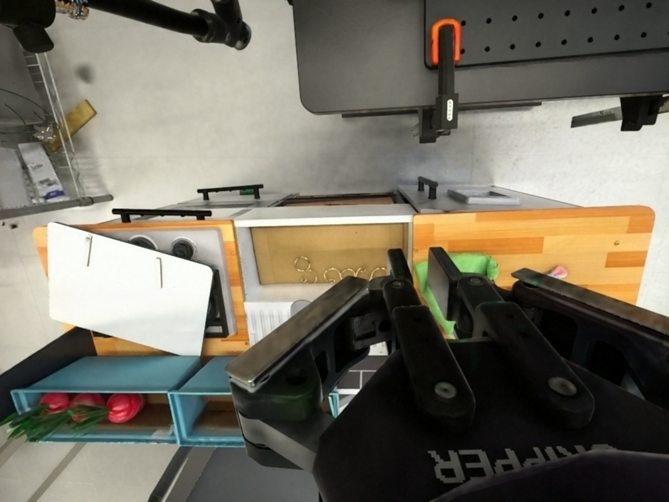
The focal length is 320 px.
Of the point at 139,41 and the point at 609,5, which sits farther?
the point at 139,41

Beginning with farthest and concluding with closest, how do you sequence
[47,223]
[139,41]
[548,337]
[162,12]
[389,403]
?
1. [47,223]
2. [139,41]
3. [162,12]
4. [548,337]
5. [389,403]

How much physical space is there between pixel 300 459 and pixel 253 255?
63.4 centimetres

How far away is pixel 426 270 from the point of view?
1.860 ft

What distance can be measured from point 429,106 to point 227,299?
1.566 feet

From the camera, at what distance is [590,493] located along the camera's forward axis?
0.03 metres

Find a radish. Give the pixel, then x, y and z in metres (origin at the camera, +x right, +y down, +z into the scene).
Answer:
(58, 417), at (-0.422, 0.256, 0.511)

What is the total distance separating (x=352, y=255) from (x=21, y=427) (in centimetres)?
59.1

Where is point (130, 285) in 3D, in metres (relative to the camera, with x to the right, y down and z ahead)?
(-0.367, 0.064, 0.596)

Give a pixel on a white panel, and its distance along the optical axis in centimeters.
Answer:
(125, 308), 61.3 centimeters

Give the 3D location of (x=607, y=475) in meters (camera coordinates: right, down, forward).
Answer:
(0.030, 0.024, 0.033)

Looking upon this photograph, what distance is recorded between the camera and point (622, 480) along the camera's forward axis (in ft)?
0.11

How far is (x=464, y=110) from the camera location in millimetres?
966

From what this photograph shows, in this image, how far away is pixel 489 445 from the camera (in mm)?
64

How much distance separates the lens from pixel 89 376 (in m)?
0.57

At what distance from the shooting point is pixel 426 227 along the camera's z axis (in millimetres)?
550

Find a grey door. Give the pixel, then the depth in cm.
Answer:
[481,200], 63.2 cm

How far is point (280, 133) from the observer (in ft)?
3.57

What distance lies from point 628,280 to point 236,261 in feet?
2.31

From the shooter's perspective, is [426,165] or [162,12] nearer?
[162,12]
